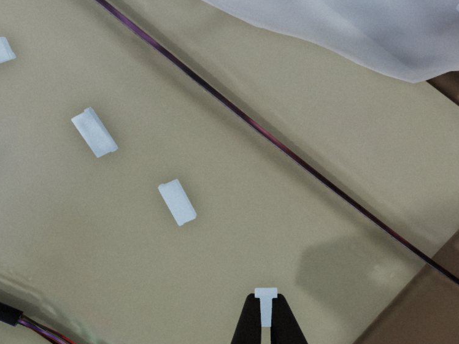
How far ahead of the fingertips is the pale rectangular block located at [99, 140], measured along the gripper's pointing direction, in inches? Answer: That'd be 1 inch.
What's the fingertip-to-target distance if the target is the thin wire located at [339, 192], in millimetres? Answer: About 41 millimetres straight-line.
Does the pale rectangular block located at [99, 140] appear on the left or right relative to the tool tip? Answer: Left, that's it.
